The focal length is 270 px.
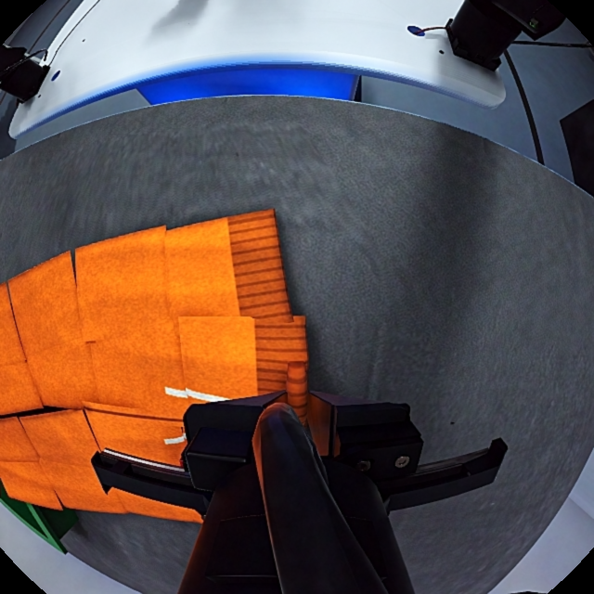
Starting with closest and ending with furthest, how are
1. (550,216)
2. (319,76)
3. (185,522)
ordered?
(550,216), (185,522), (319,76)

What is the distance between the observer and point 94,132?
17.7 centimetres

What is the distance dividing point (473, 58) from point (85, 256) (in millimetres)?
400

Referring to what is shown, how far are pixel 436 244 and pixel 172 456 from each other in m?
0.259

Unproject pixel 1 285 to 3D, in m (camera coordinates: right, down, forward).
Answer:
(-0.270, -0.011, 0.136)

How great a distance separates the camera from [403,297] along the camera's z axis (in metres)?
0.174

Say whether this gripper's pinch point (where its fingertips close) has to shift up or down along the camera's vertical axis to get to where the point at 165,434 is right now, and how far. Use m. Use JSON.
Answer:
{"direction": "down", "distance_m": 0.042}

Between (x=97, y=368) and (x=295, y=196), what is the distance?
0.200 metres

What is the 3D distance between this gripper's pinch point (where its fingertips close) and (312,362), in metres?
0.025

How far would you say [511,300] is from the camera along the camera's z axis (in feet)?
0.558

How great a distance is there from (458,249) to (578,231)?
0.179 metres

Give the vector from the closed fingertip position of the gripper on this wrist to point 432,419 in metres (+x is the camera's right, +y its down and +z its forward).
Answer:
(0.108, 0.034, 0.012)

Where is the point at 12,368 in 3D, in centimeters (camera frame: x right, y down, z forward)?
(-26.5, 6.6, 14.0)

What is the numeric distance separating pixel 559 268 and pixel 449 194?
0.143 metres

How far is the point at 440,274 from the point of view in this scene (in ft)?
0.565

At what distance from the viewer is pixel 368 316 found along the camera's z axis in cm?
17.6

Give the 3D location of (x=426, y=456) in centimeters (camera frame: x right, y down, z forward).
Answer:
(10.9, 13.4, 18.0)

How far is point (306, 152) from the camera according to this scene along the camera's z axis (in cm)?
17.2

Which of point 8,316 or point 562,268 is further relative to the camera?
point 562,268

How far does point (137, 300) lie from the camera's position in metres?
0.165

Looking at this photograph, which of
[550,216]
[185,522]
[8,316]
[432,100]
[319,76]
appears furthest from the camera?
[432,100]

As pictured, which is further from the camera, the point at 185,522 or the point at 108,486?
the point at 185,522

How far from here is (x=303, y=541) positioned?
0.012 metres

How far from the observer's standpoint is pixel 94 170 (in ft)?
0.587

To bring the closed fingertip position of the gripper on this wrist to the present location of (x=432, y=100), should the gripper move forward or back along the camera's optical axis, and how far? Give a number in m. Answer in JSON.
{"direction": "forward", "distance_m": 0.696}

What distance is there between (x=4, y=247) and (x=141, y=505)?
13.76 inches
